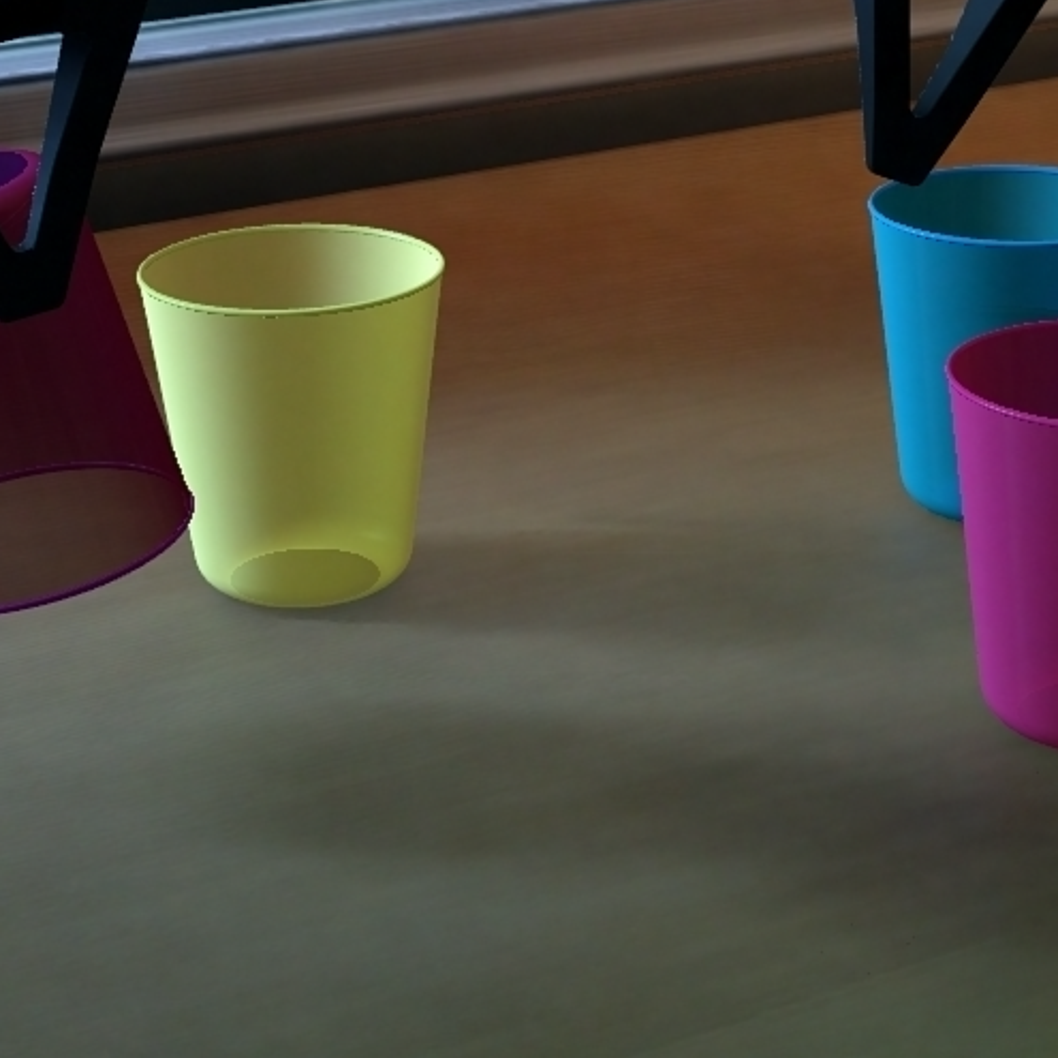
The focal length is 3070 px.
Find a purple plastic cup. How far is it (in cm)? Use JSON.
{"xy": [54, 456], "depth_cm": 63.9}
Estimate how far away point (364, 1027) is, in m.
0.584
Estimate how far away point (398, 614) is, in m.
0.773
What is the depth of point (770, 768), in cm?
68.5
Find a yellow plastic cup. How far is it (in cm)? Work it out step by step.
Pixel: (304, 488)
Edge pixels: (166, 415), (426, 415)
Size in pixels = 426 − 166 = 260 px
Real size ≈ 6.5 cm
Depth = focal length × real size / size in pixels = 3070 × 6.5 / 260 = 76.8 cm
